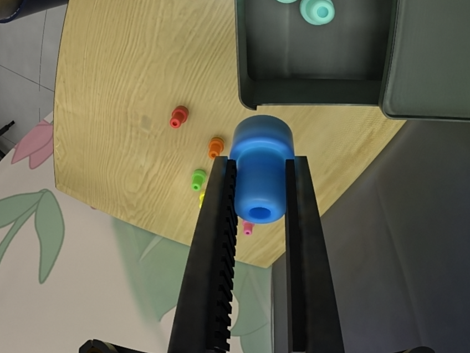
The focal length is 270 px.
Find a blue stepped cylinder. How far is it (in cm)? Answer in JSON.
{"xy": [260, 140], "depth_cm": 9.8}
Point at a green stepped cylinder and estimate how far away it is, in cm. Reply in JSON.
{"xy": [197, 181], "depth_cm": 46.9}
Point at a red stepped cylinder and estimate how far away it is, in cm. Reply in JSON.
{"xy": [182, 111], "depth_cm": 40.8}
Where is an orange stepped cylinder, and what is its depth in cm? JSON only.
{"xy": [213, 144], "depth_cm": 43.7}
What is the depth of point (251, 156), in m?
0.10
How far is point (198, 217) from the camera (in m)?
0.08
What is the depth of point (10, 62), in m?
1.02
